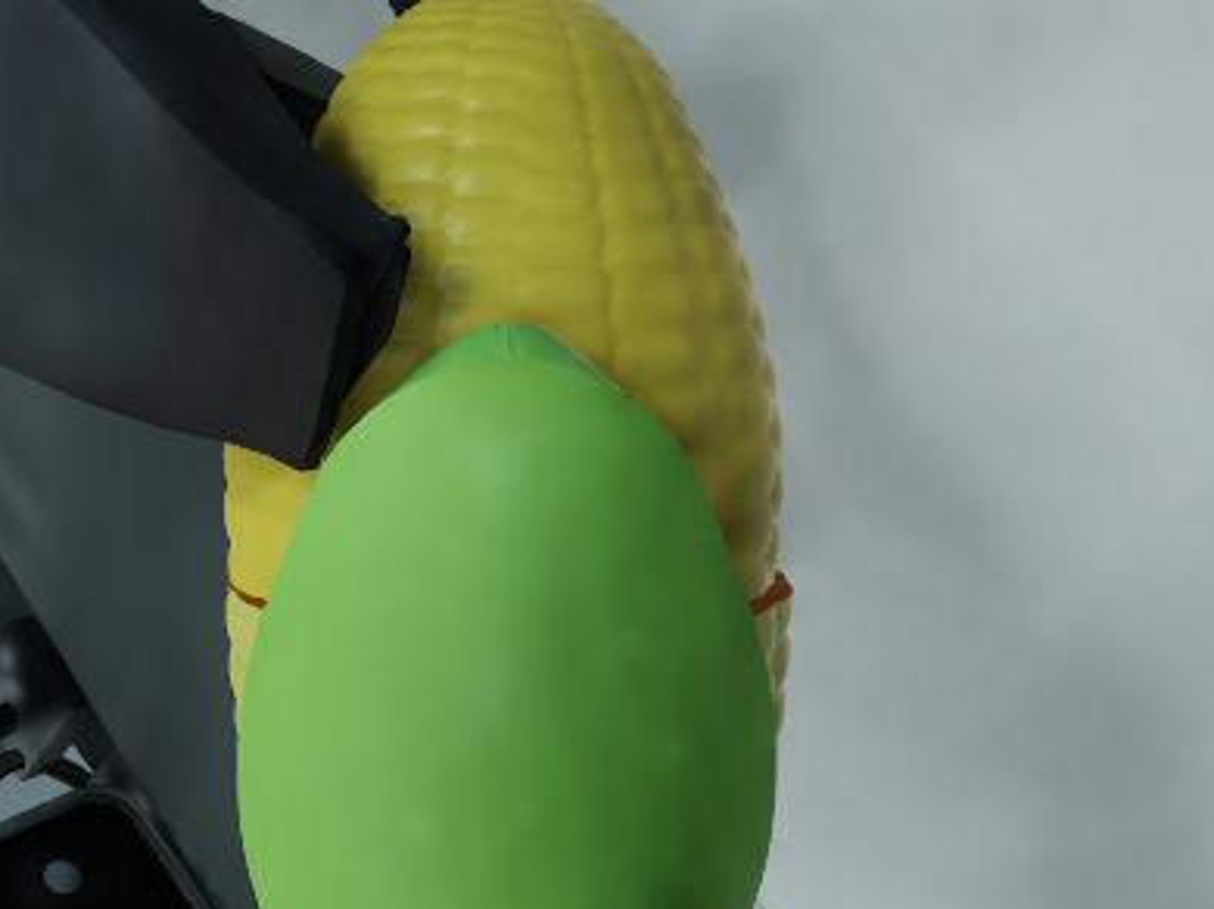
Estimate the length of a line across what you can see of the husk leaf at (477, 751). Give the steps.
Physical size ≈ 3.3 cm
Edge pixels: (237, 751), (778, 751)
Size in the image = 778 − 237 = 541 px
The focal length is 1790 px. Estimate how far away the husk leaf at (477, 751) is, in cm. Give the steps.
Depth = focal length × physical size / size in the image = 1790 × 3.3 / 541 = 10.9 cm
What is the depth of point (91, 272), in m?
0.101
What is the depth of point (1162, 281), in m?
0.199
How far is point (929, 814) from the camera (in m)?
0.228
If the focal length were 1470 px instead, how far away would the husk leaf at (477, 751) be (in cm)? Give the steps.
Depth = focal length × physical size / size in the image = 1470 × 3.3 / 541 = 9.0 cm
